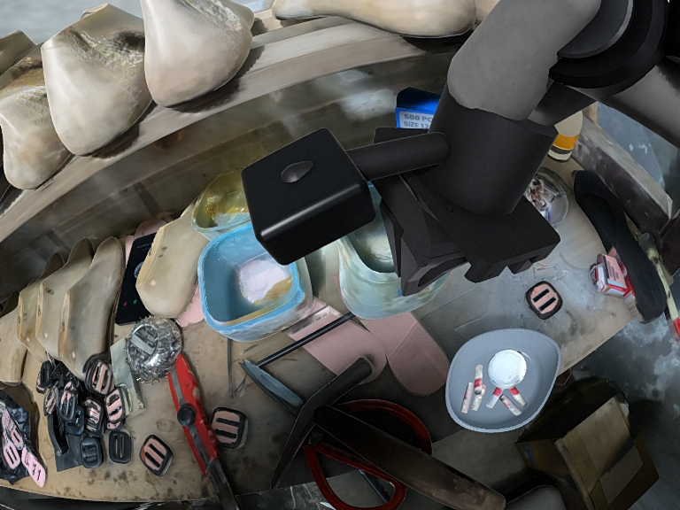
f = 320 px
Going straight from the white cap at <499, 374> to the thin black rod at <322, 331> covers 18.0cm.
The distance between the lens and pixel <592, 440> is 39.0cm.
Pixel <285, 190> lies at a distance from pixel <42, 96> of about 18.6cm.
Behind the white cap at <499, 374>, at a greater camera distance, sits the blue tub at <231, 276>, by 11.8cm.
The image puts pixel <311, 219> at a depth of 10.2cm.
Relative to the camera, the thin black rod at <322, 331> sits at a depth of 31.5cm.
